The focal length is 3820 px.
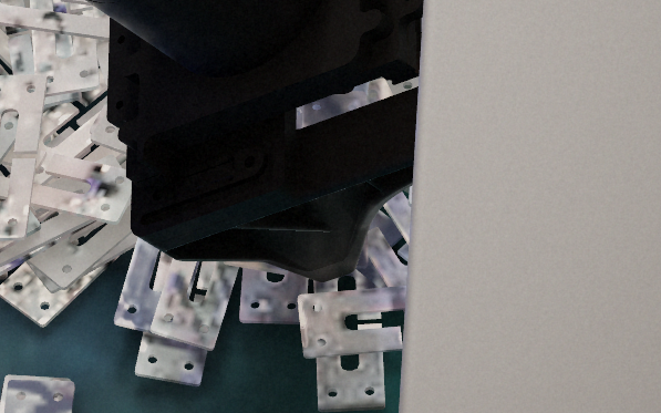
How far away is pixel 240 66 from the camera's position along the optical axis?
970 mm

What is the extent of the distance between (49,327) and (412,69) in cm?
16.4

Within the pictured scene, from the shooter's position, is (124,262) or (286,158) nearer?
(286,158)

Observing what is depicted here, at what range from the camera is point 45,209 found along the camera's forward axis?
1080 mm

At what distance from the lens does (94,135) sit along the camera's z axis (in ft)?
3.572

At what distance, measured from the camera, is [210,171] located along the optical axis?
3.250 feet

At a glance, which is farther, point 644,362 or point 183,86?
point 183,86

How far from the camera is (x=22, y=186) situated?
107.5 centimetres

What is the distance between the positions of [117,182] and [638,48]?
1.873 feet

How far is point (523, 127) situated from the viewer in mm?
510

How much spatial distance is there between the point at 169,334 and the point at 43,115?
0.279 feet

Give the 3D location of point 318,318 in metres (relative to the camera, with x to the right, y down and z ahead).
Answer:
(-0.003, 0.031, 1.056)

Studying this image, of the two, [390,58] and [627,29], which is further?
[390,58]

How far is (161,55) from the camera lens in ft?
3.260

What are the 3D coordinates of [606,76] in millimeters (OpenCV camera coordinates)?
(37, -17, 515)

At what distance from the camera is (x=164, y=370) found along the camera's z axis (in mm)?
1052

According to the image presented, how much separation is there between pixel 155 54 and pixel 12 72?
13.4 cm
